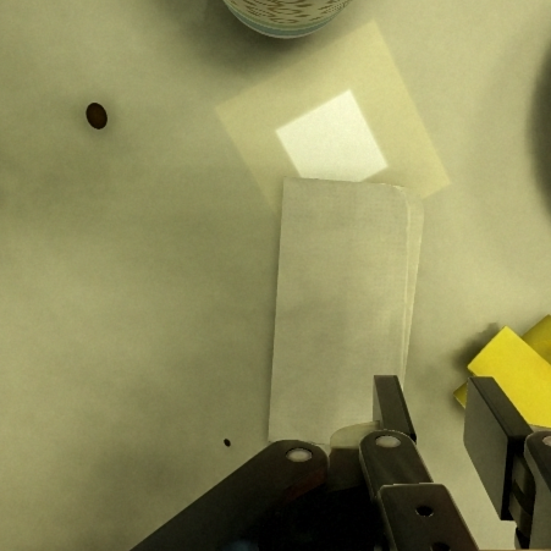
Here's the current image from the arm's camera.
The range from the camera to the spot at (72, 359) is 277 mm.
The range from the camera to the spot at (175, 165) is 263 mm.
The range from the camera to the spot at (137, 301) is 273 mm.
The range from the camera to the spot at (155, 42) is 254 mm.
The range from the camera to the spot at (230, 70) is 257 mm.
